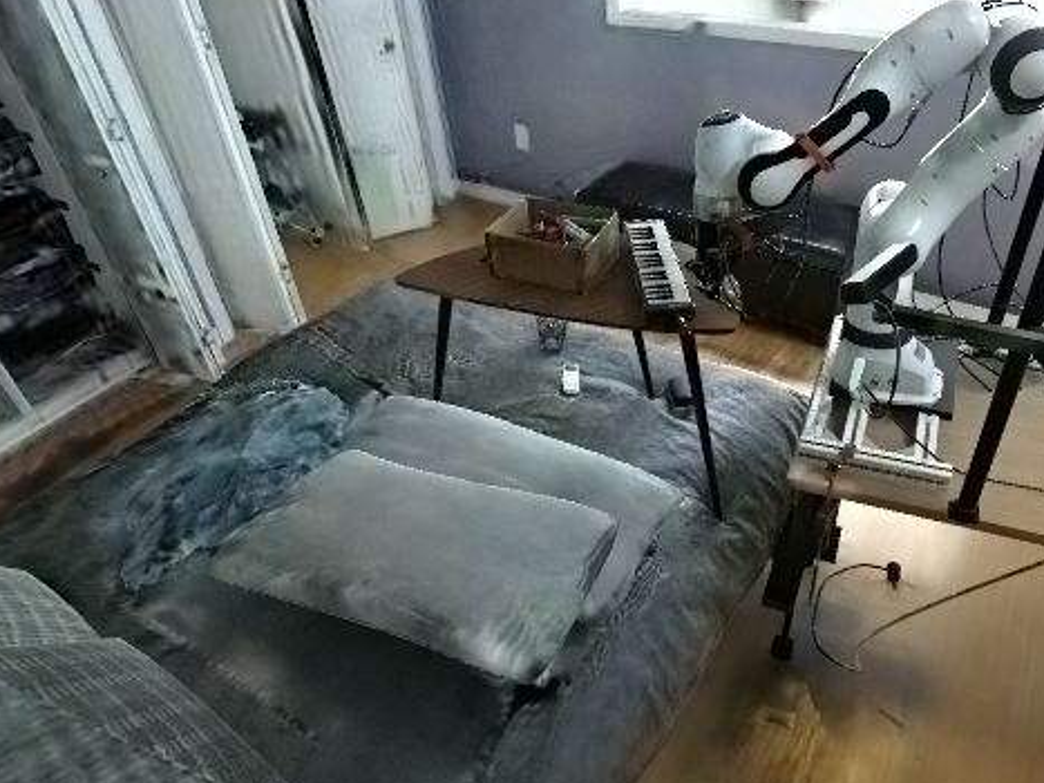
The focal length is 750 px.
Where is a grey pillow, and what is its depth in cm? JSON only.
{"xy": [327, 533], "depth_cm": 140.1}
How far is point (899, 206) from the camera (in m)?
1.274
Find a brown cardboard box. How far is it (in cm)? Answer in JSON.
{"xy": [600, 256], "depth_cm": 159.0}
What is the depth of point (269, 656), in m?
1.481
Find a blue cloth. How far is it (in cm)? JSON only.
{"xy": [164, 513], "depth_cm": 174.0}
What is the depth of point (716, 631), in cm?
158.0
